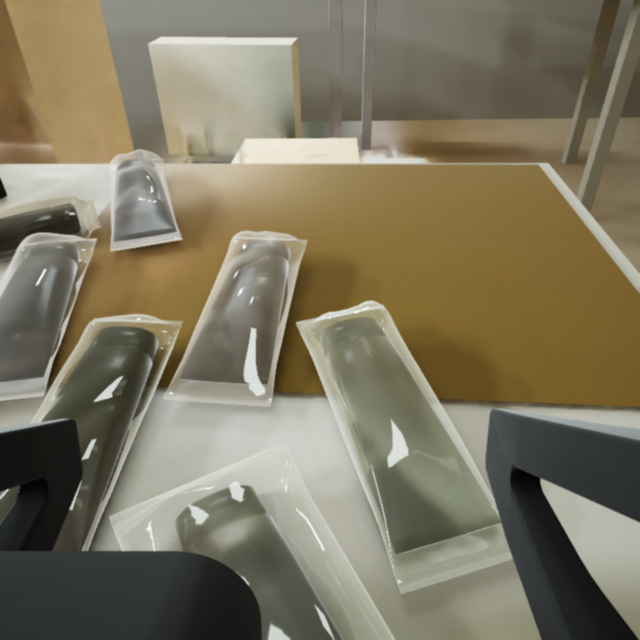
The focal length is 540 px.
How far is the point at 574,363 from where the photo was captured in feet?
1.06

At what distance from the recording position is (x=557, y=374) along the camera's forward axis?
31.7cm

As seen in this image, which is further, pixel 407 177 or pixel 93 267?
pixel 407 177

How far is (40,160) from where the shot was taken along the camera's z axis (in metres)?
1.39

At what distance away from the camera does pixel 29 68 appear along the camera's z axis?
4.162 feet

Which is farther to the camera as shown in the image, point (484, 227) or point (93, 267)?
point (484, 227)

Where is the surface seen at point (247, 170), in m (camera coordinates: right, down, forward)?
(-0.075, -0.156, 0.564)

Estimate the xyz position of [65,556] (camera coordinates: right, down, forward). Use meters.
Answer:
(-0.018, 0.017, 0.038)

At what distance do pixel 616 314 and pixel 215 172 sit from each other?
0.40 meters

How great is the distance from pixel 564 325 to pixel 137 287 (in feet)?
0.97

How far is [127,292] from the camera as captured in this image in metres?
0.39

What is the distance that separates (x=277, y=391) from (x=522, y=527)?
0.726 feet

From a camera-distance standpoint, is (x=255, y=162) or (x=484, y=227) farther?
(x=255, y=162)

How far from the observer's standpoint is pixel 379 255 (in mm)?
426

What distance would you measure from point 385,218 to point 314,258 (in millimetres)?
89

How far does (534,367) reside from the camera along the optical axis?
0.32m

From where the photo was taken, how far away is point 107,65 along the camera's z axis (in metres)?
1.71
